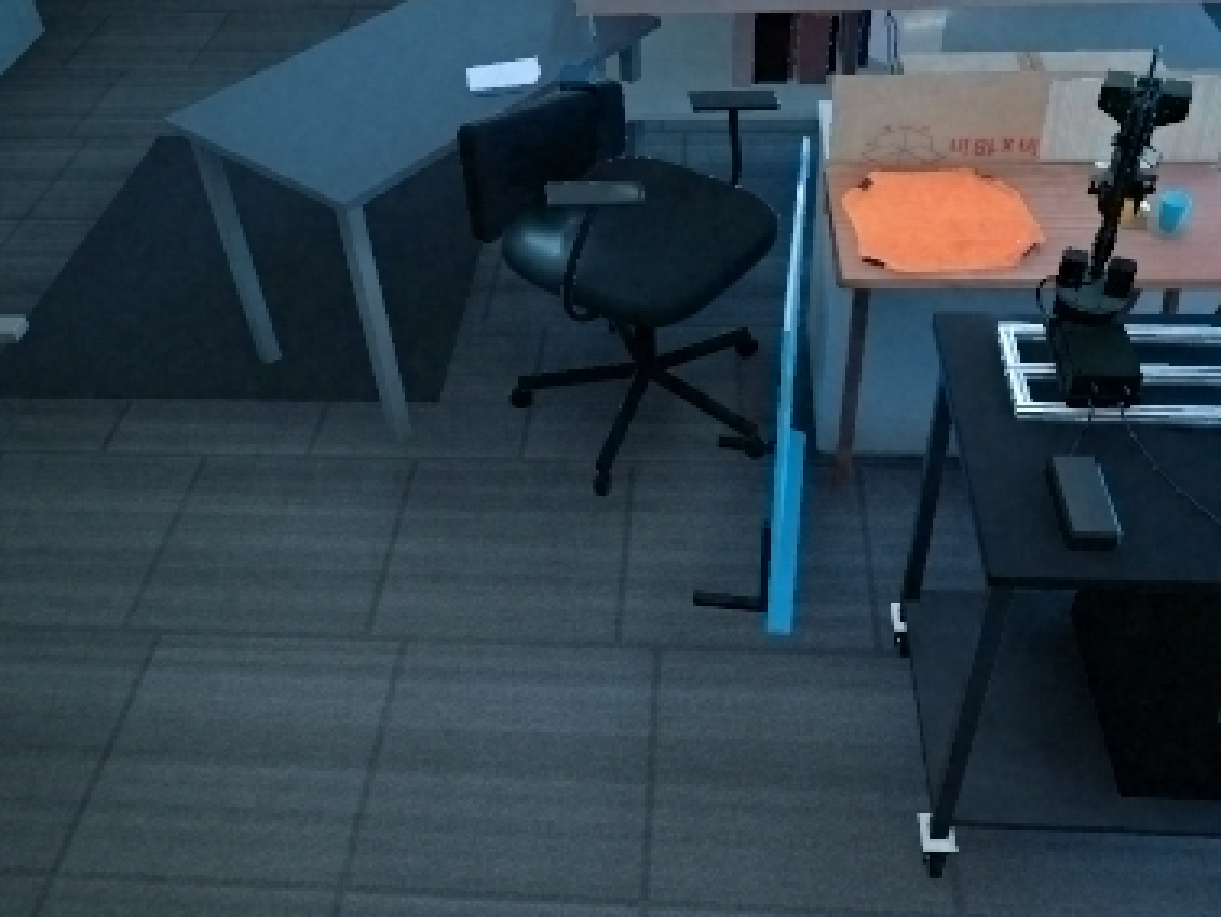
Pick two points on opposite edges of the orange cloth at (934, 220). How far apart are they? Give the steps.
Actual span ≈ 29.8 cm
Edge pixels: (852, 224), (1032, 217)
Span in pixels = √((1032 - 852)² + (224 - 217)²) = 180 px
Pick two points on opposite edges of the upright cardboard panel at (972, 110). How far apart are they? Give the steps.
Actual span ≈ 16.6 cm
Edge pixels: (972, 71), (973, 164)
Span in pixels = √((973 - 972)² + (164 - 71)²) = 93 px
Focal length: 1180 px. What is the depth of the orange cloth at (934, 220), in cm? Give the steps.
Depth = focal length · actual span / span in pixels = 1180 · 29.8 / 180 = 195.4 cm
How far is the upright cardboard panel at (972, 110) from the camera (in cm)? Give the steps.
Depth = focal length · actual span / span in pixels = 1180 · 16.6 / 93 = 210.6 cm
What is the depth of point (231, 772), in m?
2.112
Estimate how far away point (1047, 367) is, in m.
1.682
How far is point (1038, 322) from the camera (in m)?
1.788
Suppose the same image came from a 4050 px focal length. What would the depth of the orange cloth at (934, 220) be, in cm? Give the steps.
Depth = focal length · actual span / span in pixels = 4050 · 29.8 / 180 = 670.5 cm
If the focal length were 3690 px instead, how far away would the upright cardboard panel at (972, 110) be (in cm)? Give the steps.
Depth = focal length · actual span / span in pixels = 3690 · 16.6 / 93 = 658.6 cm
